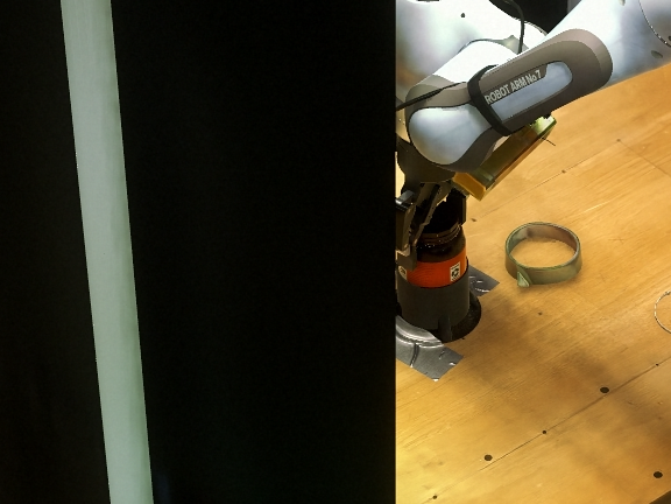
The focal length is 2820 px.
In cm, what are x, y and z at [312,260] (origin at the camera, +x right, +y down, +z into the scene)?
(-1.5, 0.6, 184.3)

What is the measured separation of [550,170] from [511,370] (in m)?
0.333

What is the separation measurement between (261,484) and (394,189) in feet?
1.178

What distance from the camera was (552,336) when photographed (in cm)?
303.6

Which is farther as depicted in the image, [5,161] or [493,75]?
[493,75]

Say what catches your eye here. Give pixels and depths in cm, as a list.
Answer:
- ring (564, 270): 308.7 cm
- black jar holder (417, 312): 302.3 cm

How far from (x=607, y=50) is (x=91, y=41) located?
37.84 inches

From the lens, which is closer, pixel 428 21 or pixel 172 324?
pixel 172 324

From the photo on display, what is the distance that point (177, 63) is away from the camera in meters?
1.833

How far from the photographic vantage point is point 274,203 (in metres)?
1.831

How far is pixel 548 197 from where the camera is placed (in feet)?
10.524

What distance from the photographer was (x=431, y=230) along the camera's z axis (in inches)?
117.11

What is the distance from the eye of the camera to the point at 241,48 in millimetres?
1764

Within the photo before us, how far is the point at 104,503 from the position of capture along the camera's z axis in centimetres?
223.4

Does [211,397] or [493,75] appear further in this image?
[493,75]

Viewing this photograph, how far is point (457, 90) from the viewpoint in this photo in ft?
8.791

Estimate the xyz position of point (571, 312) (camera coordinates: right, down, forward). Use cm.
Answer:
(25.6, 6.5, 306.5)

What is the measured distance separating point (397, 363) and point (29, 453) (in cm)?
76.6
